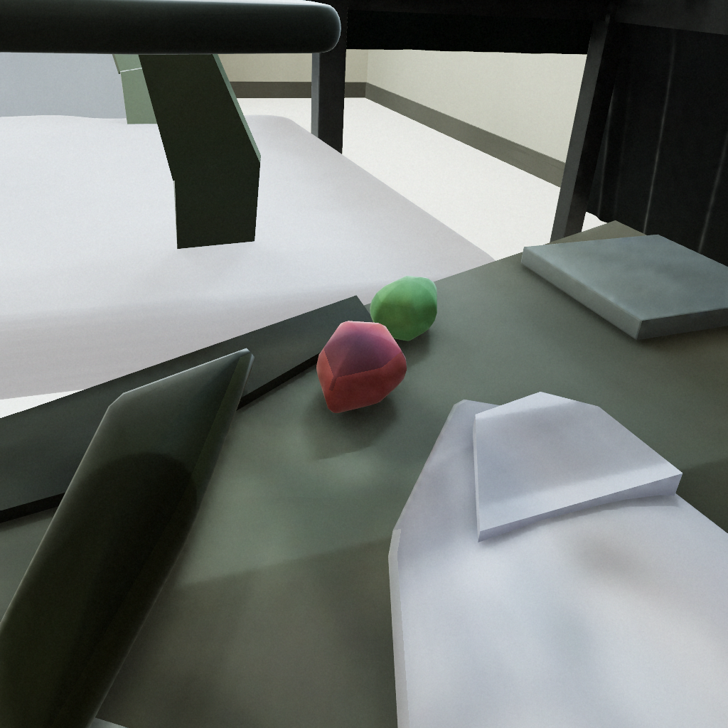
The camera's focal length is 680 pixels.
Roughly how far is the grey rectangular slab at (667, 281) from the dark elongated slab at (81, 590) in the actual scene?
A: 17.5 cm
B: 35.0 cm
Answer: B
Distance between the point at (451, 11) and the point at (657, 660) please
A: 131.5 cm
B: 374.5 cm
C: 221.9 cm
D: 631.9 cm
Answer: A
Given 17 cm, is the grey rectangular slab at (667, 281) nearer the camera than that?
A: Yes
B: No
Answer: B
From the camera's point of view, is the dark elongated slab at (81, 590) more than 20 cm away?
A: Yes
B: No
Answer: B
